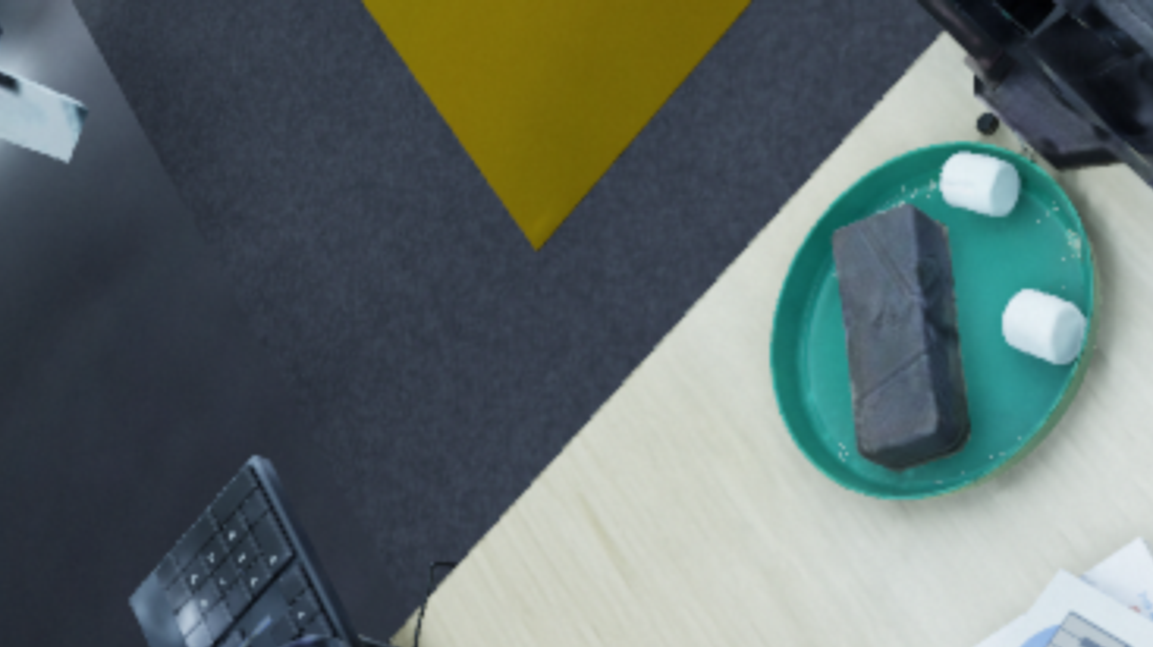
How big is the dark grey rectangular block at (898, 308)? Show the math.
True span ≈ 13.0 cm
Endpoints: (887, 211), (917, 467)
Apparent span = √((917 − 887)² + (467 − 211)²) = 258 px
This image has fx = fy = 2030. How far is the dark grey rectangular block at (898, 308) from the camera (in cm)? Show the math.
Distance = focal length × true span ÷ apparent span = 2030 × 13.0 ÷ 258 = 102.3 cm
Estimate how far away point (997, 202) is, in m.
0.995
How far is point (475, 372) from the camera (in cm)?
228.1
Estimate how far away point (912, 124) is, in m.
1.061
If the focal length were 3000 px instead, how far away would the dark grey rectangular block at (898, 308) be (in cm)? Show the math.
Distance = focal length × true span ÷ apparent span = 3000 × 13.0 ÷ 258 = 151.2 cm
